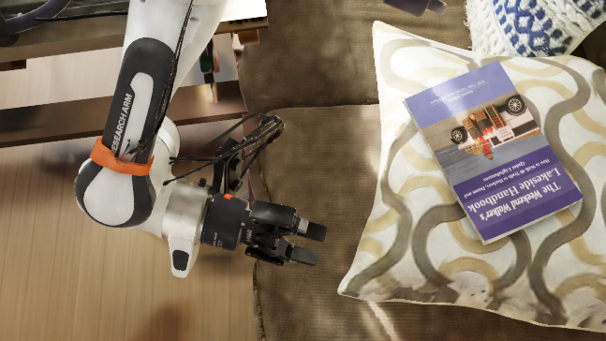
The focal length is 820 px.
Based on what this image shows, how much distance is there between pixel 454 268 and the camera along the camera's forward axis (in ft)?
3.632

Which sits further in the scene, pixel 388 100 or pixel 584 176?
pixel 388 100

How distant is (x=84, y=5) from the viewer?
4.081 feet

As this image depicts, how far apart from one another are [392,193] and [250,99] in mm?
454

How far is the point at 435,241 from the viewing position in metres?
1.110

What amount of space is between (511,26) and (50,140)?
108.7 cm

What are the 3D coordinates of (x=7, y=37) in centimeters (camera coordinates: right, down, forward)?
(-43.7, -19.7, 121.0)

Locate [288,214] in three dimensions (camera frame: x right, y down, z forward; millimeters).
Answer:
(-20, 58, 1076)

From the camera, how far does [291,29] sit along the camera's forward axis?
151.7 centimetres

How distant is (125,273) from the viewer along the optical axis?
1834mm

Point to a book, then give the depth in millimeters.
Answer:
(520,167), 1134 millimeters

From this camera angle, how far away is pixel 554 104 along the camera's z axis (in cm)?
119.3

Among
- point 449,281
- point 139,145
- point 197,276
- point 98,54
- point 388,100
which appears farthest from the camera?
point 98,54

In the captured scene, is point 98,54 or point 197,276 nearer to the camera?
point 197,276

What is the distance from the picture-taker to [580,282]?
112.3 cm

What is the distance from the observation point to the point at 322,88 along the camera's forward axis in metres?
1.486

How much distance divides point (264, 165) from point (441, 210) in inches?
15.25

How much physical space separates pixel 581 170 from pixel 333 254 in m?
0.399
